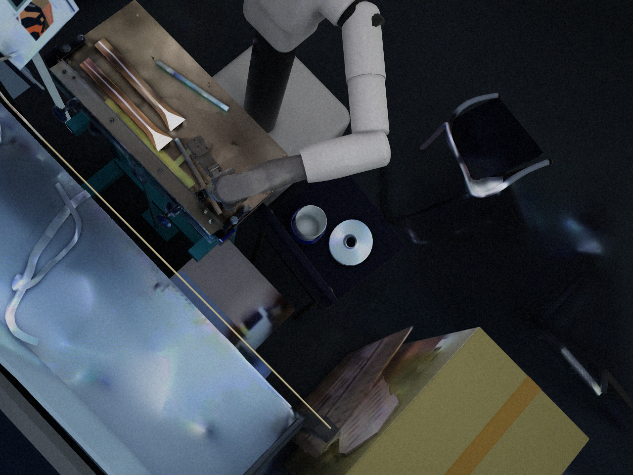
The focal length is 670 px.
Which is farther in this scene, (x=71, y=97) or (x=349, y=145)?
(x=71, y=97)

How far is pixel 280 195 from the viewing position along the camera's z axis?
270.0 cm

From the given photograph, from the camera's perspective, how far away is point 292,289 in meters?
2.624

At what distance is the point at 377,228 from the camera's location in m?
2.228

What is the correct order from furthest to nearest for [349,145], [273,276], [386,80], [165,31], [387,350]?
[386,80] → [273,276] → [387,350] → [165,31] → [349,145]

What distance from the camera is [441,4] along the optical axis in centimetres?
302.1

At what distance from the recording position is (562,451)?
1774 millimetres

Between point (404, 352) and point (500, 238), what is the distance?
2.526ft

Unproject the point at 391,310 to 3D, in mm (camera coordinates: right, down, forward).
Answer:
(302, 292, 2672)

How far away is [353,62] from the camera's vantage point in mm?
1475

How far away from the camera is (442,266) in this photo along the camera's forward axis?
9.012 ft

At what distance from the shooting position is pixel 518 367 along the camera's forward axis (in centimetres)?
180.5

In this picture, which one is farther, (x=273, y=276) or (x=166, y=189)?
(x=273, y=276)

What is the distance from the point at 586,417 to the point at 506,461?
114.3cm

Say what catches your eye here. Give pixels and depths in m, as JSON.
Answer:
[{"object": "white tape roll", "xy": [347, 253], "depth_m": 2.177}, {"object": "loose white strip", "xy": [25, 280], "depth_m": 1.829}, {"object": "cardboard offcut", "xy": [358, 431], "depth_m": 1.867}]

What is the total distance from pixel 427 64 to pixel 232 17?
86.8 centimetres

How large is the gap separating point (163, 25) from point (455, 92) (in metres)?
1.280

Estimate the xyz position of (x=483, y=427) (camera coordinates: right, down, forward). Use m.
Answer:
(0.440, 0.498, 1.754)
